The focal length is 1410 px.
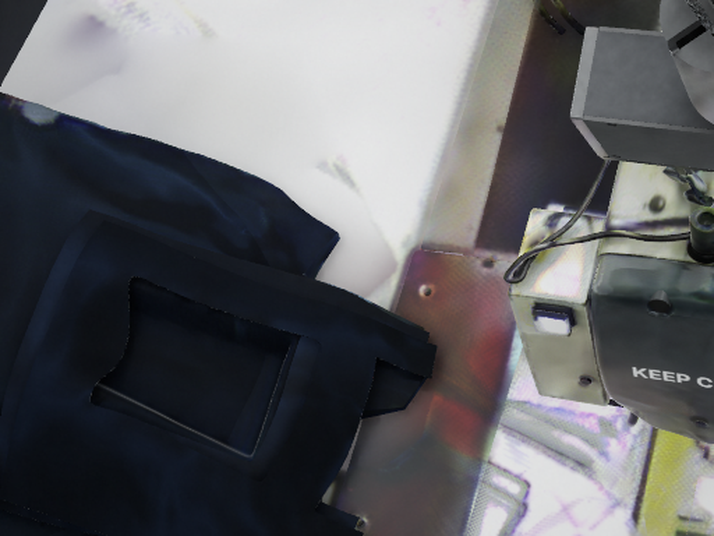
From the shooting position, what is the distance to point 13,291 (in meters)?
1.17

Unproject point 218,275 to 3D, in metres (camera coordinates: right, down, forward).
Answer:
(-0.117, 0.006, 1.182)

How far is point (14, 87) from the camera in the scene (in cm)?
147.5

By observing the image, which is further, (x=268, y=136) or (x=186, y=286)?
(x=268, y=136)

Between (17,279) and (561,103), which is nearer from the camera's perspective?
(17,279)

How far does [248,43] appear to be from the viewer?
1425 millimetres

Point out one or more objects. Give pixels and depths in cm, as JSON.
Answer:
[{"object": "sewing machine switch", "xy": [555, 327], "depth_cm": 86.7}, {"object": "dark looped cable", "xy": [532, 253], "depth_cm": 86.3}]

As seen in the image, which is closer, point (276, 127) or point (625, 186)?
point (625, 186)

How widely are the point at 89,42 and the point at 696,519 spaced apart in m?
0.81

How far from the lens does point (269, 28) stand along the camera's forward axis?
142.9 centimetres

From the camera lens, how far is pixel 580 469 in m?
1.10

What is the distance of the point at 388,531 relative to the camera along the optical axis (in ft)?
3.67

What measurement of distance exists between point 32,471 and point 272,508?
197 millimetres

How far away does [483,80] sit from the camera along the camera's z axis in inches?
52.26

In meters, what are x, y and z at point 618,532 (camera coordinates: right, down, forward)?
(0.199, 0.201, 1.069)

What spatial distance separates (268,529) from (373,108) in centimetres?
43.9

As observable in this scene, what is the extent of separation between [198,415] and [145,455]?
0.202 feet

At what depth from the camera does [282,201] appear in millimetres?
1294
